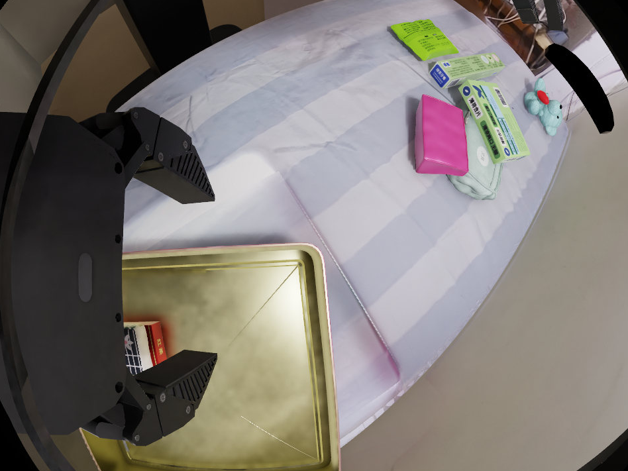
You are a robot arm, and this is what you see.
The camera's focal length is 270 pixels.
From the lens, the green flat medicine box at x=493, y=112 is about 11.2 in away.
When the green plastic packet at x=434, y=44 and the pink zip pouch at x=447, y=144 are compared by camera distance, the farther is the green plastic packet.
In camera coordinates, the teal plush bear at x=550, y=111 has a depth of 13.3 in.
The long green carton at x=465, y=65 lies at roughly 12.9 in from the camera.
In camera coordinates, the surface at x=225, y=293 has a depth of 10.6 in.
